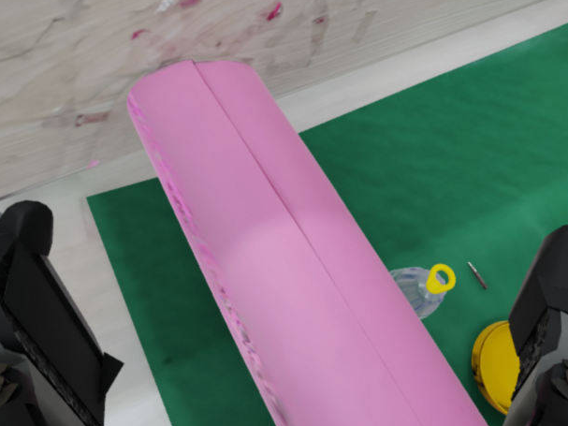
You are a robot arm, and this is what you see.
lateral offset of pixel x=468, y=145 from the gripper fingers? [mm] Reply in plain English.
I need to move sideways to line up with pixel x=468, y=145, and the move is 182 millimetres right.
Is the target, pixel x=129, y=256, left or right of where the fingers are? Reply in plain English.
Measured against the claw, pixel x=129, y=256 lies left.
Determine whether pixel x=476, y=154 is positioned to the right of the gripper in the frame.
yes
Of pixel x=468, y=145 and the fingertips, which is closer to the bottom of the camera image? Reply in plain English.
The fingertips are closer to the bottom edge than pixel x=468, y=145.
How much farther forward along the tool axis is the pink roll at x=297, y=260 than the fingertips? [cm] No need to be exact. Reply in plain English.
Measured along the approach axis, the fingertips are short of the pink roll at x=297, y=260 by 8 centimetres.
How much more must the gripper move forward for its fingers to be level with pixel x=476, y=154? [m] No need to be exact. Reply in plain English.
Projected onto the approach axis, the distance from the fingertips to pixel x=476, y=154 comes to 0.26 metres.
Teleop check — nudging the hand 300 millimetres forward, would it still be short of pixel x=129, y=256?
no
